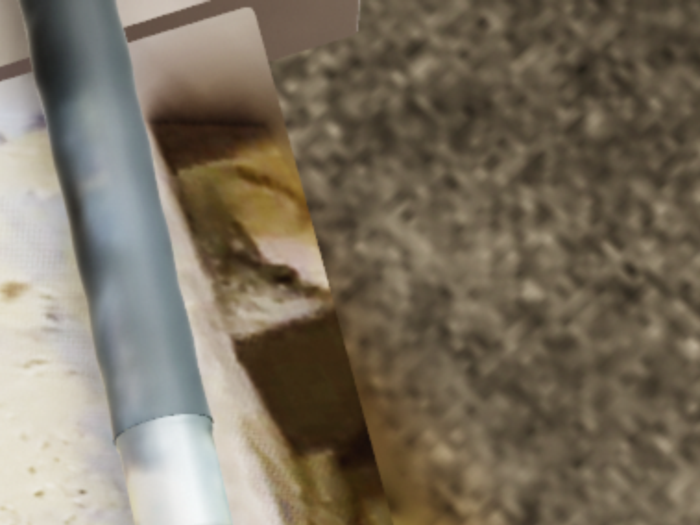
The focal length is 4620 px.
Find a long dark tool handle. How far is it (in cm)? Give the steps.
Position in the image: (126, 267)
Endpoints: (88, 316), (182, 295)
Span in the image = sqrt((182 - 88)^2 + (316 - 295)^2) = 96 px
Physical span ≈ 3.8 cm
Depth = focal length * physical span / span in the image = 4620 * 3.8 / 96 = 182.9 cm
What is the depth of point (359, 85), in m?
2.280
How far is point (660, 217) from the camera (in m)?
2.266
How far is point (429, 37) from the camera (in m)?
2.288
